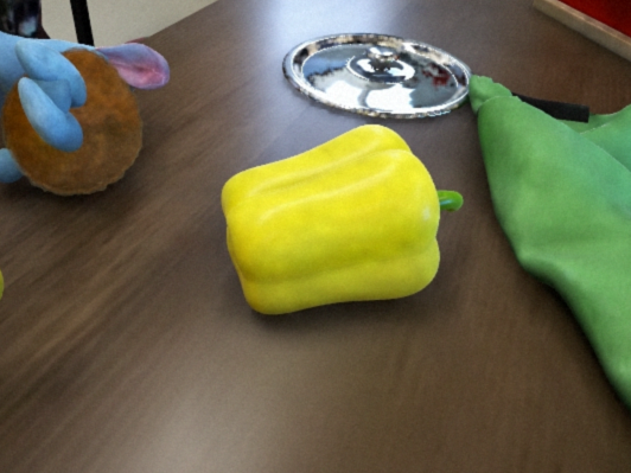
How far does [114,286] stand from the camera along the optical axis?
17.7 cm

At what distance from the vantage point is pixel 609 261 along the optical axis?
178 millimetres

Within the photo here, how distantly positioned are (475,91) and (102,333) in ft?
0.648

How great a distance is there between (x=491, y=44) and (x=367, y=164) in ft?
0.768

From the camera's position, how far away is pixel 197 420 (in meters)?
0.144

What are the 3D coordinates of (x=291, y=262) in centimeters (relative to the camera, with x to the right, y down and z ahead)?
(-0.6, 0.7, 15.2)

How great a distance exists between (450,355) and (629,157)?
0.136 meters

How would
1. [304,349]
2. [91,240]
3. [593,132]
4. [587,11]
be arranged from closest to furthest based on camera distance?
[304,349]
[91,240]
[593,132]
[587,11]

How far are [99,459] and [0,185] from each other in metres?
0.120

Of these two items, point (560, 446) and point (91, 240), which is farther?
point (91, 240)

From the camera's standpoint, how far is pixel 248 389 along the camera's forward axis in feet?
0.499

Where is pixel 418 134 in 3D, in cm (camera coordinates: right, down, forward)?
(4.5, -4.5, 26.1)

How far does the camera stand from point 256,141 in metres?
0.247

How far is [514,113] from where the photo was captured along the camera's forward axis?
234mm

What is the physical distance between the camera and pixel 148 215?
0.204 m

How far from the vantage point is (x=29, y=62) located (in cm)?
17.3

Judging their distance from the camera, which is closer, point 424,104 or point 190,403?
point 190,403
